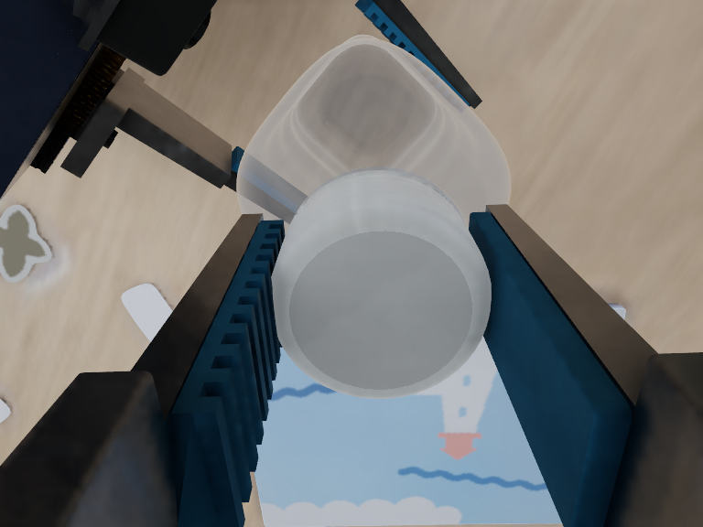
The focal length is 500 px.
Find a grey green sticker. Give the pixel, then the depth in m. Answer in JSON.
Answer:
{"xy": [21, 229], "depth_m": 0.304}

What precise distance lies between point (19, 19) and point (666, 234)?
1.097ft

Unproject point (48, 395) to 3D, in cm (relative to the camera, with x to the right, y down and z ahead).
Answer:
(-22.1, 9.6, 36.3)

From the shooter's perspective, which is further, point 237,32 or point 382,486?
point 382,486

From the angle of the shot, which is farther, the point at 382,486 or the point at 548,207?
the point at 382,486

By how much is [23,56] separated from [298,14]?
0.16m

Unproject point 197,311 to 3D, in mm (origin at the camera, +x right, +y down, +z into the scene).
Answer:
(-18, 5, 56)

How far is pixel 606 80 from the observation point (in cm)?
26.9

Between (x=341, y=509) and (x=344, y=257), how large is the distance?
1.276ft

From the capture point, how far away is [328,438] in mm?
372

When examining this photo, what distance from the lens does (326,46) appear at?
0.860 feet

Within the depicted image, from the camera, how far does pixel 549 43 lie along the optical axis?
26.1 cm

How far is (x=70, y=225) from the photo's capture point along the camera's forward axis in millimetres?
306

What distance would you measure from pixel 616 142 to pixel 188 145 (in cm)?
24.1

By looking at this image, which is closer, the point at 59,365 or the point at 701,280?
the point at 701,280

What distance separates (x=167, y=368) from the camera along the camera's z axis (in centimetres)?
4.7

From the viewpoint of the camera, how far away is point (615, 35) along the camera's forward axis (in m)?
0.26

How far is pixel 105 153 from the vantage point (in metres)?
0.29
